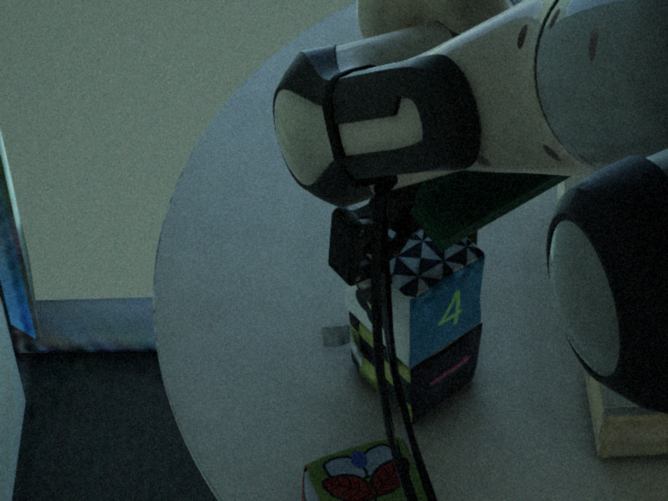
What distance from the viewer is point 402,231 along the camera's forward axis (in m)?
1.318

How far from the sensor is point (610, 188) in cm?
73.4

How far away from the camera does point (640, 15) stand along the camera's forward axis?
79.2 centimetres

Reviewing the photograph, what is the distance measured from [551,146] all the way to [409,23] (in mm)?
283

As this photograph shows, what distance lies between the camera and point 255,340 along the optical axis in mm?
1524

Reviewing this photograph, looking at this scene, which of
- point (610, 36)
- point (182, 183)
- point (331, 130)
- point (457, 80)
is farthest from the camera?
point (182, 183)

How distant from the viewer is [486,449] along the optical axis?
1442 mm

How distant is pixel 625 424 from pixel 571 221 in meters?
0.685

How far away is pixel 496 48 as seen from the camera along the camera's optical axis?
2.989ft

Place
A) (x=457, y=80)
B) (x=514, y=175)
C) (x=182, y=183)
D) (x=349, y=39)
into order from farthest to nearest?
(x=349, y=39) → (x=182, y=183) → (x=514, y=175) → (x=457, y=80)

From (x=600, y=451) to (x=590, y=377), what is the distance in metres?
0.065

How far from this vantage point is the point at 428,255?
4.473ft

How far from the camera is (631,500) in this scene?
140.5 centimetres

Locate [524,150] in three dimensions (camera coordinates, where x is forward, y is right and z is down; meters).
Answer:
(0.915, 0.097, -0.051)

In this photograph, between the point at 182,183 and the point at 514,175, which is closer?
the point at 514,175

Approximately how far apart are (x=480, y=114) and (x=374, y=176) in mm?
126

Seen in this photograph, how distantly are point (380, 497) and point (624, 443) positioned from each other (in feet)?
0.731

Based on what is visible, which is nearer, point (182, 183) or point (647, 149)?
point (647, 149)

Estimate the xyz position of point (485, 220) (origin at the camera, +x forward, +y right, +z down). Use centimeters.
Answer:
(121.9, 10.3, -2.0)

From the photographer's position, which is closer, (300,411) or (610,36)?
(610,36)

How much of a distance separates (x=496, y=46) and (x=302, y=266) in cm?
68.7

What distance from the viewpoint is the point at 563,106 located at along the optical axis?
33.56 inches

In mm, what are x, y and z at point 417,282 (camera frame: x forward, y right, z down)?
(1347, 63, 24)
